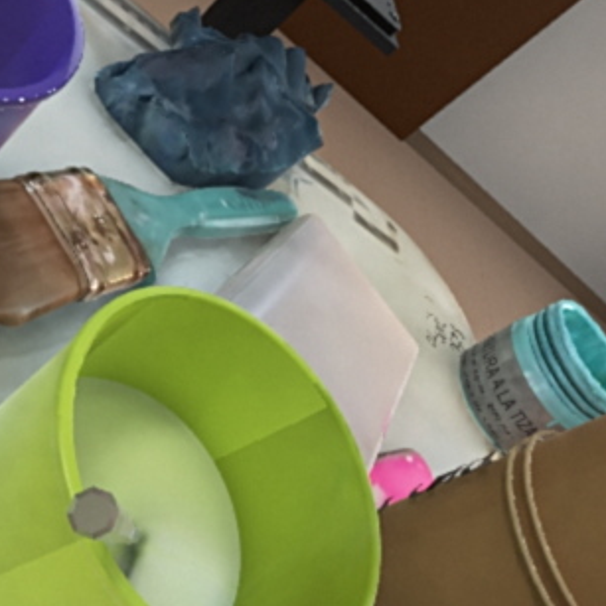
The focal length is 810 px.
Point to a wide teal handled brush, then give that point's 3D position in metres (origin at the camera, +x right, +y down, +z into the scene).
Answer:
[48,259], at (-0.082, -0.014, 0.256)

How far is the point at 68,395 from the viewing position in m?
0.140

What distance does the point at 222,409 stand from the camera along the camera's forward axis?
0.699 ft

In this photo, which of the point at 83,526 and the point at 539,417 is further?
the point at 539,417

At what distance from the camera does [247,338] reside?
0.196 metres

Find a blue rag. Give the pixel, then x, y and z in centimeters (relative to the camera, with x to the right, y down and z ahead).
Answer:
(263, 87), at (-1.9, -9.8, 37.3)

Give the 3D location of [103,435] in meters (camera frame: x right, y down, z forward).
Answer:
(-0.050, 0.033, 0.198)

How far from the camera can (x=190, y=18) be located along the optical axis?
0.425m

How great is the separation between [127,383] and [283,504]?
2.04 inches

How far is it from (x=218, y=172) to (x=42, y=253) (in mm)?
118

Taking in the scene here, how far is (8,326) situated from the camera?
242mm

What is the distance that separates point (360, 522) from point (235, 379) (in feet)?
0.156

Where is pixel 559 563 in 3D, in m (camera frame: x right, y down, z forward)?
(0.057, 0.059, 0.183)

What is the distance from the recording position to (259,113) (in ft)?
1.223

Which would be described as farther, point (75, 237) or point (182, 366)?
point (75, 237)

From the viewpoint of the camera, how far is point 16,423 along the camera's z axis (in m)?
0.154

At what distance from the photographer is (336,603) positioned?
174 mm

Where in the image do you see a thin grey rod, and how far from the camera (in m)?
(87,508), 0.075 m

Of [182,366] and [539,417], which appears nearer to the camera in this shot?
[182,366]

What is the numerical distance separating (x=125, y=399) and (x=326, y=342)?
140 millimetres
